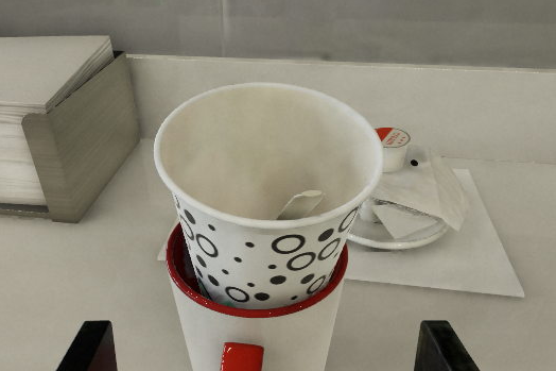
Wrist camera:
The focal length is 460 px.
Operator: Can you see if the crumpled napkin at pixel (x=440, y=201) is left of the fingertips? (yes/no)
Robot: no
Operator: How far ahead of your fingertips is the napkin holder at pixel (x=94, y=152), counting only the way the gripper faces?
Robot: About 12.1 in, forward only.
Operator: How much approach distance remains between the fingertips and the spoon?
Robot: 0.5 in more.
Operator: How far across, left or right, is the napkin holder at pixel (x=94, y=152) from the jaws?
Robot: It comes to 6.2 in to the left.
Operator: wrist cam says up or down from the tool axis for the spoon?
Robot: Shift up.
Operator: Measure how far the spot at pixel (x=493, y=107) is from the gripper's fingertips.
Robot: That's about 17.1 in.
